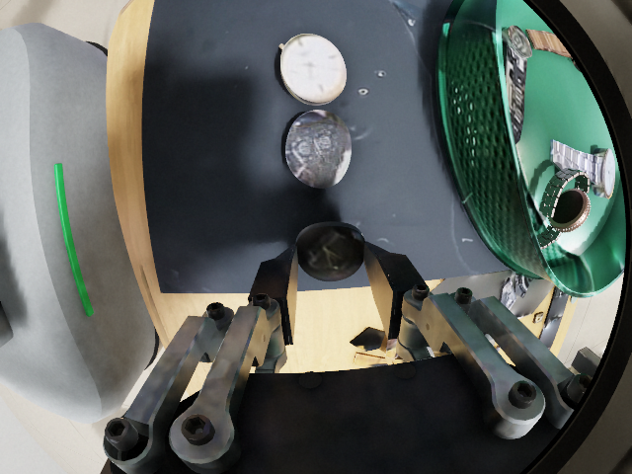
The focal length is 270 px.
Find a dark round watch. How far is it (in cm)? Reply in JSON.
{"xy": [323, 258], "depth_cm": 13.5}
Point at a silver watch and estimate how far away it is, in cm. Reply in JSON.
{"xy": [595, 171], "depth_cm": 14.4}
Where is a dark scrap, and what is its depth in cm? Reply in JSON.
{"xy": [371, 335], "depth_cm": 18.3}
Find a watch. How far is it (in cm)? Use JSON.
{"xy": [311, 63], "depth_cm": 12.3}
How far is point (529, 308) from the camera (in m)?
0.190
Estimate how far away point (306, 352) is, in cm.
18.8
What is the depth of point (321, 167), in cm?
14.1
